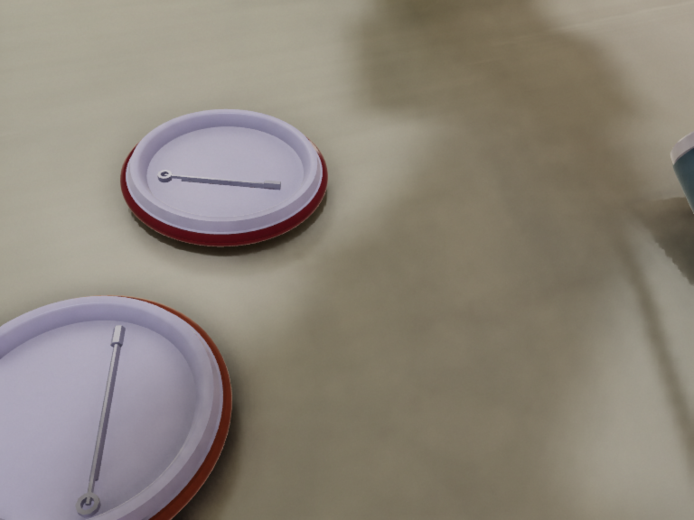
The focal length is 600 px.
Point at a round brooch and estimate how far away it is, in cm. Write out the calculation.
Pixel: (199, 182)
Endpoints: (120, 177), (328, 177)
Span in the image = 328 − 120 = 208 px
True span ≈ 5.0 cm
Distance from the camera = focal length × true span ÷ span in the image = 600 × 5.0 ÷ 208 = 14.4 cm
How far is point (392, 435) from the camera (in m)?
0.108
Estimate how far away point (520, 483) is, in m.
0.104
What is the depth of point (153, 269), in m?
0.131
